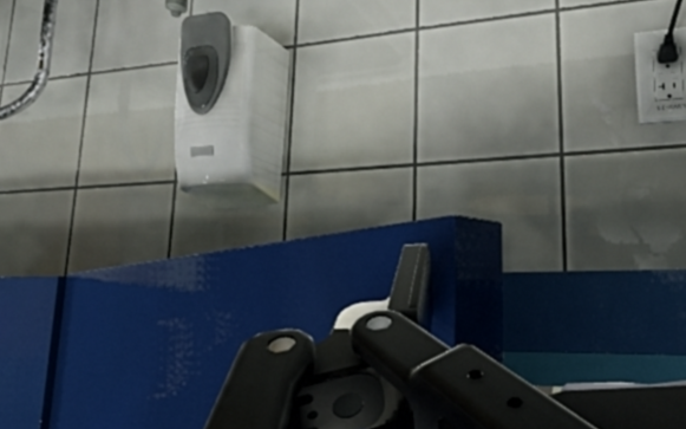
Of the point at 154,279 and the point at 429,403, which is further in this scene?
the point at 154,279

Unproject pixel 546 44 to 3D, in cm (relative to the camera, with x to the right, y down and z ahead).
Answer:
(27.7, -22.9, 70.7)

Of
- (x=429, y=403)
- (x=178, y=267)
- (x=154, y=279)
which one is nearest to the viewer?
(x=429, y=403)

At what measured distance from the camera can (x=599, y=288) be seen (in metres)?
0.326

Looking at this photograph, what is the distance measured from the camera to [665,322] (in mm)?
304

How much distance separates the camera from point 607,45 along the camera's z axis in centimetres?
66.7

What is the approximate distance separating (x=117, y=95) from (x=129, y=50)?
8.0cm

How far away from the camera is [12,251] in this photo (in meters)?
1.114

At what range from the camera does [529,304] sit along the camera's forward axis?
0.347 m

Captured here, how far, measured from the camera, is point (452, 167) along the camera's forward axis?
0.747m

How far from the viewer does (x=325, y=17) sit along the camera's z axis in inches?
34.85

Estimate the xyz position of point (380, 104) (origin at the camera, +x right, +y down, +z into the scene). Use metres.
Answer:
(0.065, -0.159, 0.815)

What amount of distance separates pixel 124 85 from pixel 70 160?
15.7 centimetres

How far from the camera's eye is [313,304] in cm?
21.1

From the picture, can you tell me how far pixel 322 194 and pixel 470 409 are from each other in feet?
2.493

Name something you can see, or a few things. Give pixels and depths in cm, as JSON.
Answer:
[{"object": "dispenser", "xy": [208, 49], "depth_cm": 82.7}, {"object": "wall socket", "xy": [677, 90], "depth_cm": 61.0}]

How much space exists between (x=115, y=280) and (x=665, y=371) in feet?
1.152
